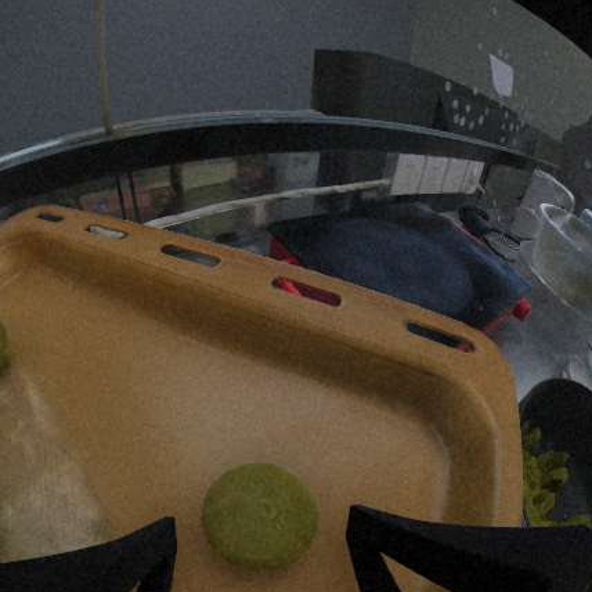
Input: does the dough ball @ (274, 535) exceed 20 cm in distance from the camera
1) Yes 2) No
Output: 2
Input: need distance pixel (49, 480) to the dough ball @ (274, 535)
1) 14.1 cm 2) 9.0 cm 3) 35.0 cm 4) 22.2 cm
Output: 2
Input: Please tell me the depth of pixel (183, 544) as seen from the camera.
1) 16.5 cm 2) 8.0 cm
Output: 2
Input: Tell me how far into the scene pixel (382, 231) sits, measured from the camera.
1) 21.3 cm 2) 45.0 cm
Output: 2
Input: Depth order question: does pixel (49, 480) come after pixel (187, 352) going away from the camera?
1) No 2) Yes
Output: 1
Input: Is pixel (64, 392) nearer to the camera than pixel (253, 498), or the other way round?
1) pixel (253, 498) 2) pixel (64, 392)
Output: 1
